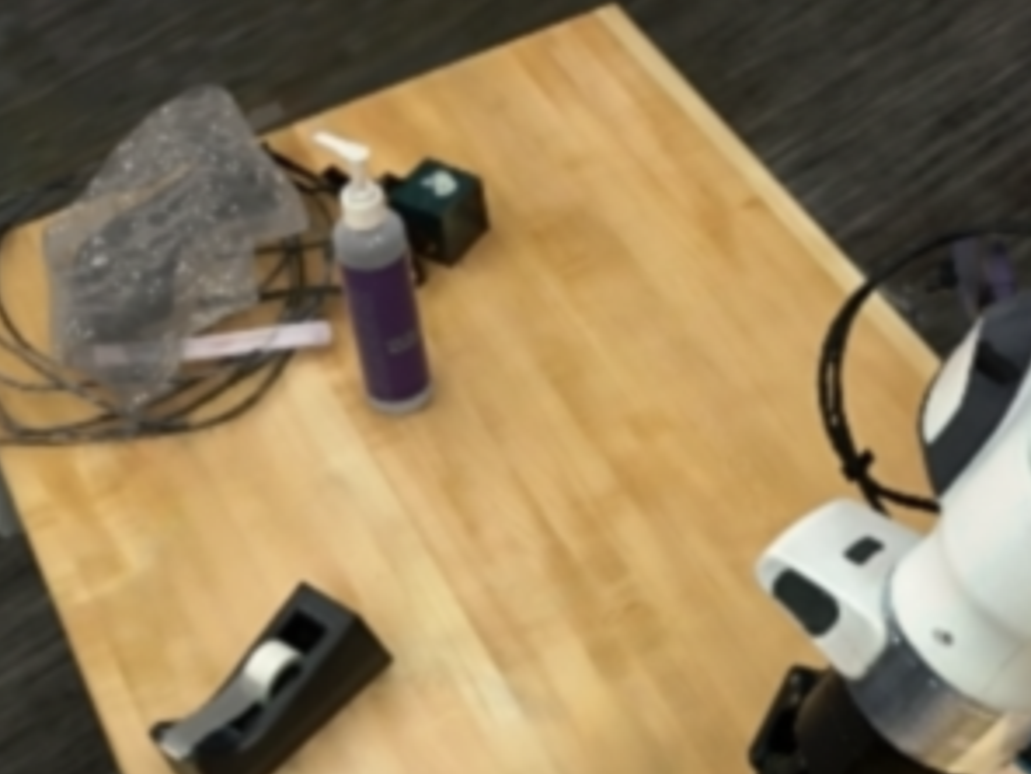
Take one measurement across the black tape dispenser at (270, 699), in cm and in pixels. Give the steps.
Actual span ≈ 6.5 cm
Edges: (236, 665), (309, 739)
Span in pixels = √((309 - 236)² + (739 - 665)²) = 104 px
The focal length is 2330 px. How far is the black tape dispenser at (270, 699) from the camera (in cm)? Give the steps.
Distance from the camera = focal length × actual span / span in pixels = 2330 × 6.5 / 104 = 145.6 cm
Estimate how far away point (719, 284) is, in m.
1.614
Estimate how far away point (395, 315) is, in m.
1.518
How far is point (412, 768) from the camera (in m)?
1.366
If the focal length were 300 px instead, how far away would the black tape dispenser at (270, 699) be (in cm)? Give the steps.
Distance from the camera = focal length × actual span / span in pixels = 300 × 6.5 / 104 = 18.8 cm
